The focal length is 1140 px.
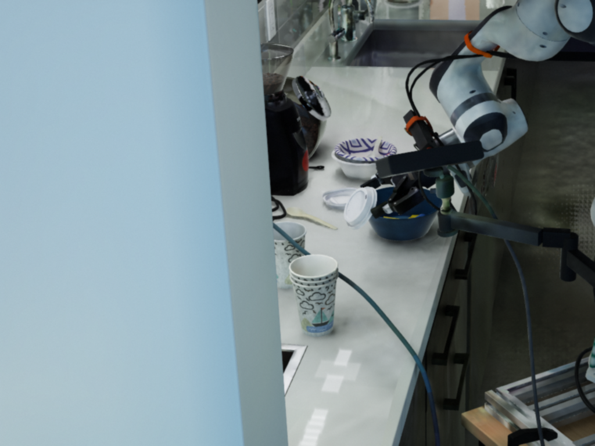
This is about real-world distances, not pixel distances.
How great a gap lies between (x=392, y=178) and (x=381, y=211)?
0.079 m

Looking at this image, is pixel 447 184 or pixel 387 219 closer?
pixel 447 184

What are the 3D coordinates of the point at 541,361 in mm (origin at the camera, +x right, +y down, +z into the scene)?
(764, 433, 3562)

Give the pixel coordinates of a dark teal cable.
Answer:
[420,365]

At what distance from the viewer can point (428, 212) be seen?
8.188 ft

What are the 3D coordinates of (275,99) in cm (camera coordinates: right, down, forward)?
(-5.1, -28.4, 261.8)

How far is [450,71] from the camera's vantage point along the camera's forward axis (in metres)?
2.141

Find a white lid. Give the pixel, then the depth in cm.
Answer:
(360, 200), 226.2 cm

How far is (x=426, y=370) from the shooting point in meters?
2.147

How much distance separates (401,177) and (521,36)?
0.416 meters

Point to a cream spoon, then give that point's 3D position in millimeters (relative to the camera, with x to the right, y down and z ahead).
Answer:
(292,212), at (-11, -24, 2589)

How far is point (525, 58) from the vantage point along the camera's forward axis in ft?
6.471

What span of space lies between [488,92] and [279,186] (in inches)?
27.39

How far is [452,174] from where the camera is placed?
220.1cm

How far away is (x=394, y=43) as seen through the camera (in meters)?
4.099

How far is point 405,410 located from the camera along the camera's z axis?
1901 millimetres

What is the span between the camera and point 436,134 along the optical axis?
2.245 meters

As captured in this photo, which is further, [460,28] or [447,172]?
[460,28]

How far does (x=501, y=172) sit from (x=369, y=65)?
629 millimetres

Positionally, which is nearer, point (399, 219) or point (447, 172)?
point (447, 172)
